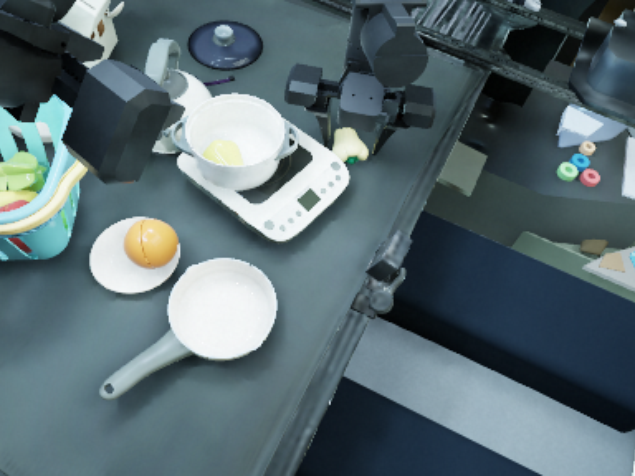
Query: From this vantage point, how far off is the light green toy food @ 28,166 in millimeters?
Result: about 622 mm
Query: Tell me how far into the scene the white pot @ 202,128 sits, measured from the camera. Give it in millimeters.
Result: about 671 mm
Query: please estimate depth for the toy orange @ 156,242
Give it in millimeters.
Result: about 585 mm
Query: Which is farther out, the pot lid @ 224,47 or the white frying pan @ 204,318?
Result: the pot lid
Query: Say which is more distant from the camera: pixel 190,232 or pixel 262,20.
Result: pixel 262,20
